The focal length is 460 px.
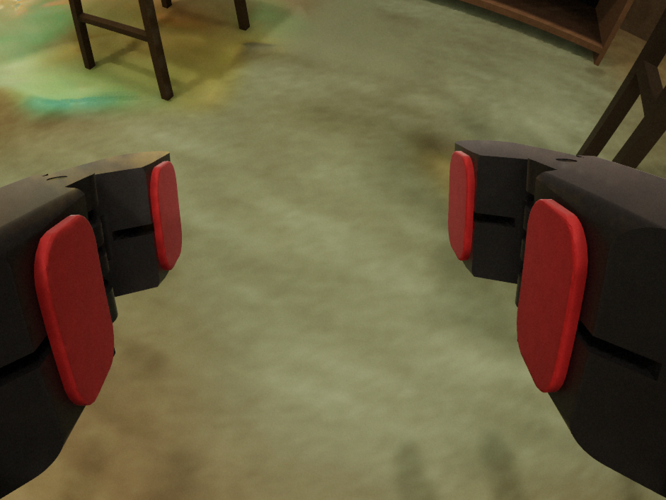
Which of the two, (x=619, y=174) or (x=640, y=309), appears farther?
(x=619, y=174)

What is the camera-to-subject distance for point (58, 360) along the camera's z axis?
0.068 m

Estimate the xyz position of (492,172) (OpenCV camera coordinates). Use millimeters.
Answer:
(46, -22, 127)

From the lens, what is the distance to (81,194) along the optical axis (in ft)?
0.284

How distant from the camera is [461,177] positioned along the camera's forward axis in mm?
140

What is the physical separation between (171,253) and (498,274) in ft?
0.343

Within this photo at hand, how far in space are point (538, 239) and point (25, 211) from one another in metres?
0.096

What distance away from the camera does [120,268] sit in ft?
0.422

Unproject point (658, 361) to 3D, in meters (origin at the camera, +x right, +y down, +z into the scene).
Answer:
(0.047, 0.017, 0.054)

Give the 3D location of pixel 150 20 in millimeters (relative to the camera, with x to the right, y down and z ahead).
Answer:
(-412, -513, 895)

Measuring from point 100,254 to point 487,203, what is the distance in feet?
0.364

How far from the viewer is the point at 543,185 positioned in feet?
0.280

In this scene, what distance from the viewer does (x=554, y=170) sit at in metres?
0.093

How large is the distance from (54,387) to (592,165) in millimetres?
125

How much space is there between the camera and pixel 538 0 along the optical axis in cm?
137.7

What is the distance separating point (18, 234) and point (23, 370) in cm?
2.2

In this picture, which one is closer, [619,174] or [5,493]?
[5,493]

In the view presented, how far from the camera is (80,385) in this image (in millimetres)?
72

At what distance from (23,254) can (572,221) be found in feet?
0.287

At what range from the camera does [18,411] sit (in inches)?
2.31
